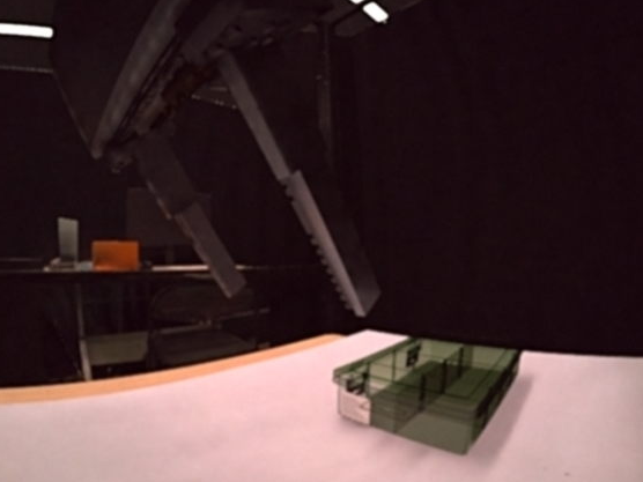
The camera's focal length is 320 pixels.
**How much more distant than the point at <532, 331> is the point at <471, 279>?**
186 millimetres.

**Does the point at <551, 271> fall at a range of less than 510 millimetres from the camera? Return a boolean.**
False

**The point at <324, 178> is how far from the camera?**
96 millimetres.

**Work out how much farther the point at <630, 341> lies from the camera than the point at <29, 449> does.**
543 millimetres.

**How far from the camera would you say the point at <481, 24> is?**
1083 millimetres.

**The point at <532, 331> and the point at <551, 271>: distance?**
223 millimetres.

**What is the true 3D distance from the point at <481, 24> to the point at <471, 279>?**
1119 millimetres.

